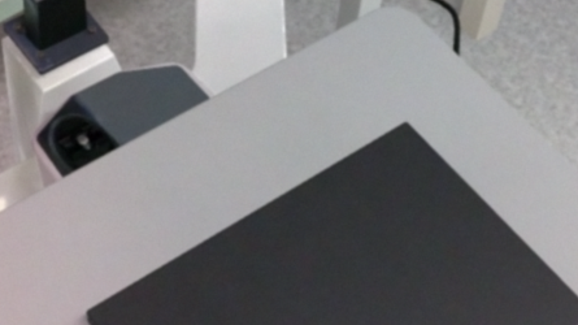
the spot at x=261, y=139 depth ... 1.14 m
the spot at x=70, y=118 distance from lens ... 1.21 m
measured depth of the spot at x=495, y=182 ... 1.13 m
